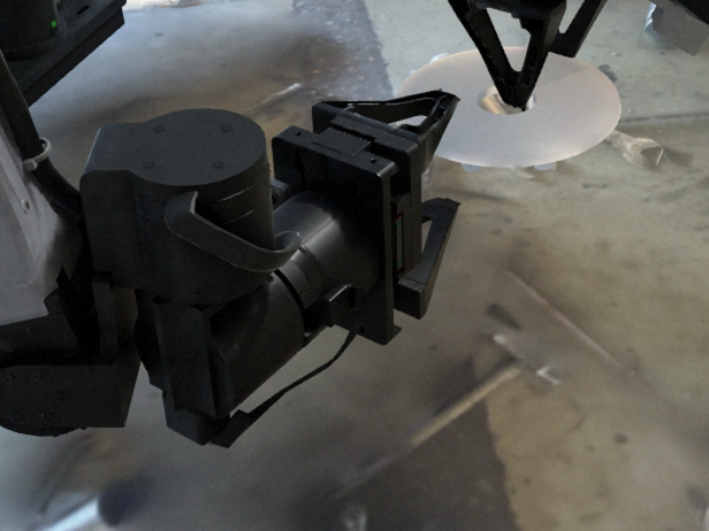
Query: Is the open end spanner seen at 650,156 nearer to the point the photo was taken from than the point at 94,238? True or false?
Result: False.
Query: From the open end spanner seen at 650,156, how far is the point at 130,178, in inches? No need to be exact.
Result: About 17 inches.
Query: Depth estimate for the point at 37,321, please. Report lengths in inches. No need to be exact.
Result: About 21 inches.
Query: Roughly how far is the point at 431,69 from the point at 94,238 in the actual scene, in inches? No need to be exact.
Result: About 11 inches.
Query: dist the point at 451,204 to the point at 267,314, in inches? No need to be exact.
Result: About 7 inches.
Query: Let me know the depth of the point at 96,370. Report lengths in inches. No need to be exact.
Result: About 22 inches.
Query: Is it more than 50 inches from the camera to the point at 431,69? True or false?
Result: False.
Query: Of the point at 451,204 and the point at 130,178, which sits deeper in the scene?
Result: The point at 451,204.
